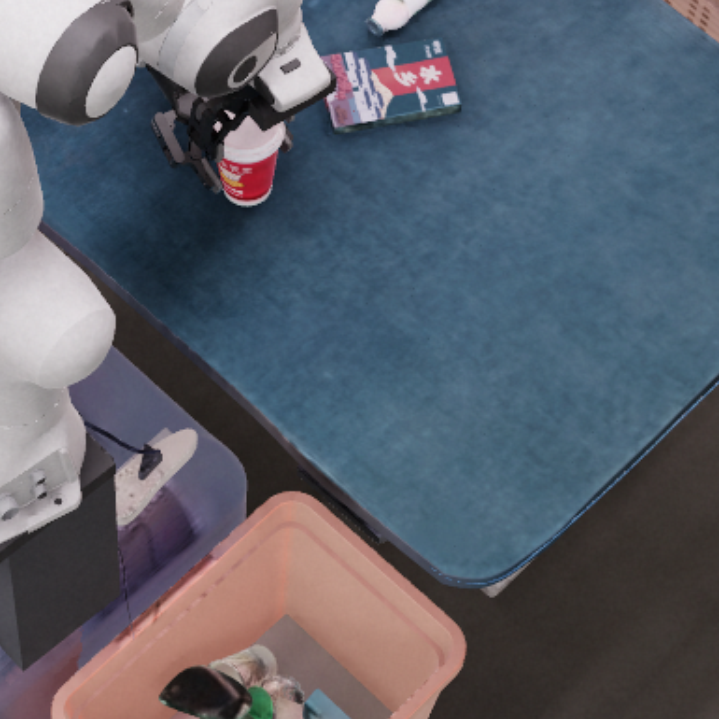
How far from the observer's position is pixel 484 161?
118.33 inches

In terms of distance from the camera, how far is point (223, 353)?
9.406ft

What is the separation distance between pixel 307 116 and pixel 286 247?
6.84 inches

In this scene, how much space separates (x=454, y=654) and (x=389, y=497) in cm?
40.7

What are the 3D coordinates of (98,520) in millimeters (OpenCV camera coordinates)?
(-276, 169, 2887)

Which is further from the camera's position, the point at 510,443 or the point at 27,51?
the point at 510,443

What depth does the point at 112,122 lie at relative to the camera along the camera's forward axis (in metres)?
3.004

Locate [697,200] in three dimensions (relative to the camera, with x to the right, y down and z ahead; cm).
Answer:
(37.5, -17.6, 299.5)

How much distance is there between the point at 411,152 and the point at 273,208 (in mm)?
171

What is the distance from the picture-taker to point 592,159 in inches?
118.69

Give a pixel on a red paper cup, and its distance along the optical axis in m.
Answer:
(253, 183), 2.912 m

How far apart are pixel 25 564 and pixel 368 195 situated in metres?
0.549

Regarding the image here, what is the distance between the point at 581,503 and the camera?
280.3 cm

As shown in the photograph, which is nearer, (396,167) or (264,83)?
(264,83)

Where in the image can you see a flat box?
(357, 98)

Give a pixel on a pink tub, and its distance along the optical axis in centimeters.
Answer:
(249,678), 324.7 centimeters

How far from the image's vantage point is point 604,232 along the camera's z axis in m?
2.968

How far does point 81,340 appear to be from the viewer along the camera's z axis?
2.426 meters

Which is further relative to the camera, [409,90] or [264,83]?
[409,90]

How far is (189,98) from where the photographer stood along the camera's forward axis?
292.0 centimetres
